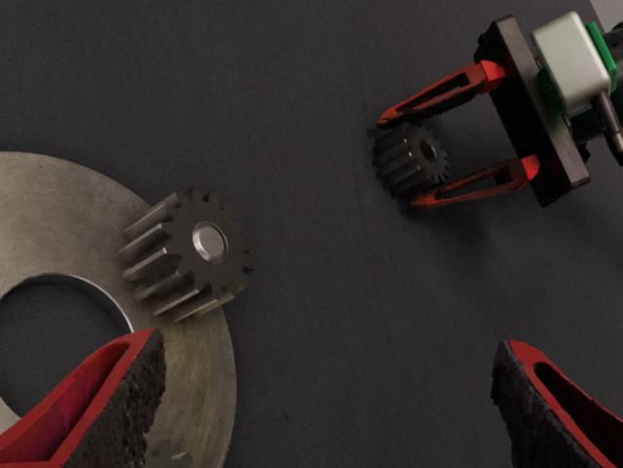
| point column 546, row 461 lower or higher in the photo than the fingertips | lower |
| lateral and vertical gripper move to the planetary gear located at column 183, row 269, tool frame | left by 4.5 centimetres, down by 1.4 centimetres |
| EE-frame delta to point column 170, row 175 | left by 6.1 centimetres, up by 0.5 centimetres, forward by 15.7 centimetres |
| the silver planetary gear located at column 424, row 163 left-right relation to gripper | right |
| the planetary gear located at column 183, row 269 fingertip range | 10.2 centimetres |
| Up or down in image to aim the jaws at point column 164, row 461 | down |
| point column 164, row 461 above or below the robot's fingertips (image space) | below |
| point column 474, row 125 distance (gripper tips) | 44.1 centimetres |
